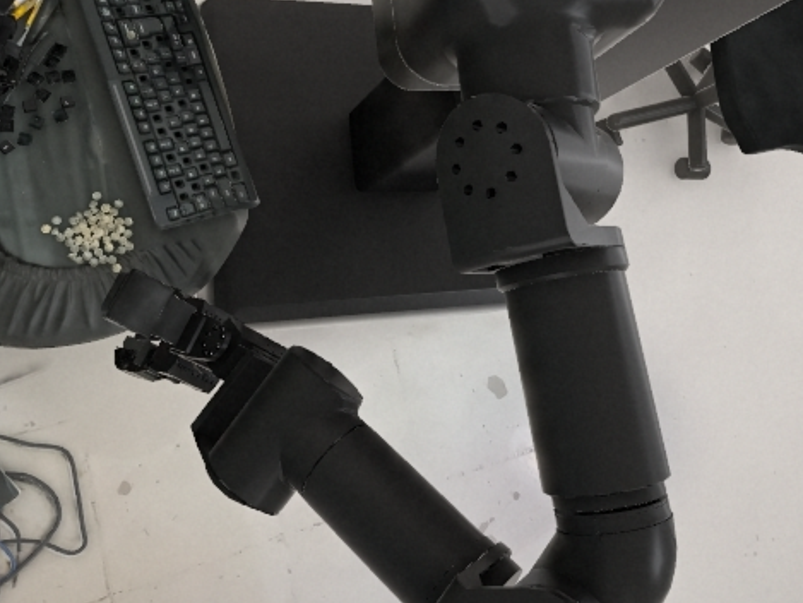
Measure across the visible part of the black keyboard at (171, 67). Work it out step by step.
Physical size ≈ 14.4 cm
Opposite edges: (109, 89), (208, 55)
Size in pixels = sqrt((208 - 109)^2 + (89 - 55)^2) = 105 px
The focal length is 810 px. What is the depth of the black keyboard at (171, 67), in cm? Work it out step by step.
Depth = focal length * physical size / size in pixels = 810 * 14.4 / 105 = 111.1 cm
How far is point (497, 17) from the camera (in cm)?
55.7
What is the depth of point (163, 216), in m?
1.090
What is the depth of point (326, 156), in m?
1.384
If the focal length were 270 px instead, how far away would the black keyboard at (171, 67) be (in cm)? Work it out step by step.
Depth = focal length * physical size / size in pixels = 270 * 14.4 / 105 = 37.0 cm
